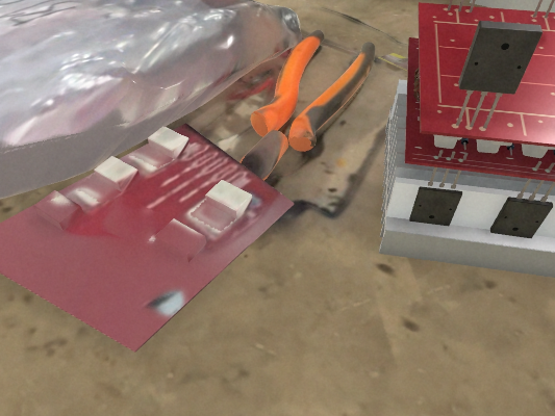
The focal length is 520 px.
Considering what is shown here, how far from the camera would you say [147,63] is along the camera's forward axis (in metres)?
0.318

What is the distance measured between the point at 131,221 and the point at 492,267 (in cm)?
20.0

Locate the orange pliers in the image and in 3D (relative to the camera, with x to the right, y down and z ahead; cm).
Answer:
(272, 150), at (-0.3, -3.6, 32.4)

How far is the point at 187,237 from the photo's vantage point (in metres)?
0.273

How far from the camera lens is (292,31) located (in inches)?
15.43

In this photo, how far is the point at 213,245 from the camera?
0.279 meters

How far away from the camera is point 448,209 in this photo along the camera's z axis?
268 millimetres

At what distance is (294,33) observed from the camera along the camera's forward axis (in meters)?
0.392

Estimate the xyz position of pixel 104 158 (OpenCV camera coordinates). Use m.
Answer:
(-0.107, -0.031, 0.322)

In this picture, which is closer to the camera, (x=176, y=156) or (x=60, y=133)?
(x=60, y=133)

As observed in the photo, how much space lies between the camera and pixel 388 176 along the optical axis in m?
0.301

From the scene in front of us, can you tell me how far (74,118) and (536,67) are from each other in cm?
23.7

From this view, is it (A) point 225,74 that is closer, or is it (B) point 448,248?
(B) point 448,248

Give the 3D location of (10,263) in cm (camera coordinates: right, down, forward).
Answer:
(-14.0, 2.9, 27.2)

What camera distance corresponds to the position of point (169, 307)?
257 millimetres

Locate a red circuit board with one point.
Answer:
[507, 61]

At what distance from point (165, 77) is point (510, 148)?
0.653 feet

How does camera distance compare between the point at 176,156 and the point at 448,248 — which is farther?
the point at 176,156

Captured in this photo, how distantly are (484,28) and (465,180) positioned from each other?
4.01 inches
